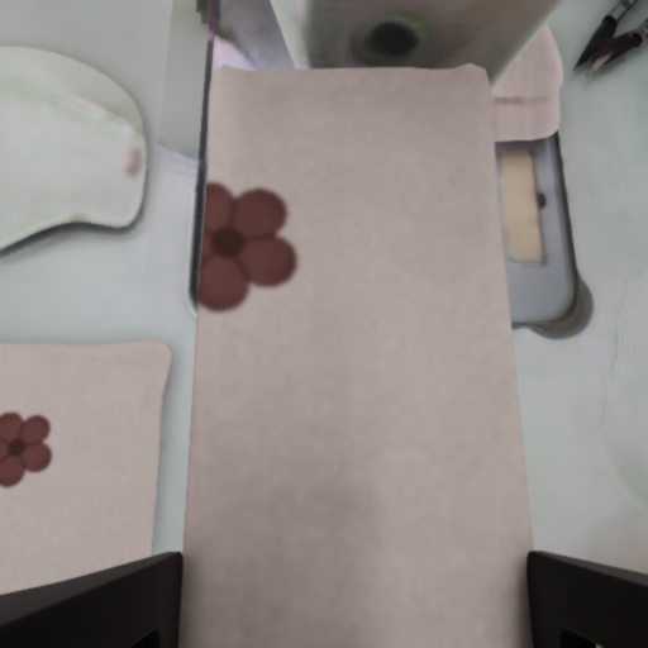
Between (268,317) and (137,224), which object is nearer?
(268,317)

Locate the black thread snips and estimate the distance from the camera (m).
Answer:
(639,34), 0.286 m

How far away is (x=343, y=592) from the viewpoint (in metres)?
0.10

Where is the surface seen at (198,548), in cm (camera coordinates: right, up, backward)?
(-2.3, -4.2, -10.1)

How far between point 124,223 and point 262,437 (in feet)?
0.60

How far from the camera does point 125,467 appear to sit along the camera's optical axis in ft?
0.75

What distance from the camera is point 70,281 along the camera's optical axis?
0.25 m

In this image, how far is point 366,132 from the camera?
0.419 ft

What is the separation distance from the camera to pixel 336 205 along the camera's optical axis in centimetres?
12.2

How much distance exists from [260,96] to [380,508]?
9.6cm

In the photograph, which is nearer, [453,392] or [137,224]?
[453,392]

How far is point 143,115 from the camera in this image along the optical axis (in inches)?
11.03

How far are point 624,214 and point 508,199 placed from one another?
0.06 m

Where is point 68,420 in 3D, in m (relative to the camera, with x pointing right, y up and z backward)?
(-0.109, -0.041, -0.234)

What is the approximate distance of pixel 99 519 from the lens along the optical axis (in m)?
0.22

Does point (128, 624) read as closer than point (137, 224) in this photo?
Yes

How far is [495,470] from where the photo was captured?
0.11m

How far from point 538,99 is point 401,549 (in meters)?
0.24
